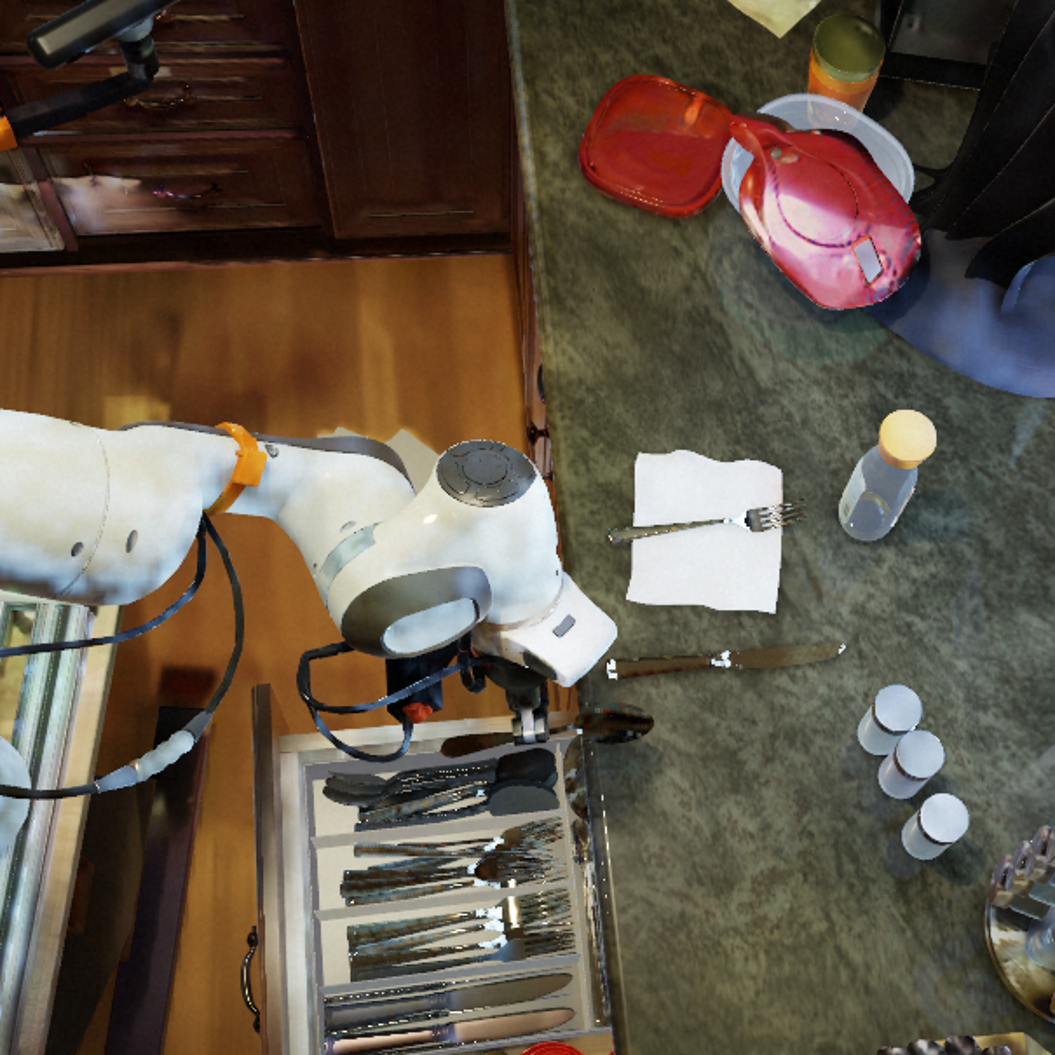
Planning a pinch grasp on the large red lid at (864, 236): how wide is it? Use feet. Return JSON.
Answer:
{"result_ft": 0.5}
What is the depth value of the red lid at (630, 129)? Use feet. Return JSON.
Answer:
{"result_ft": 5.8}
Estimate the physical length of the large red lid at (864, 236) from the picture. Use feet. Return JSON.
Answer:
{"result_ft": 0.8}
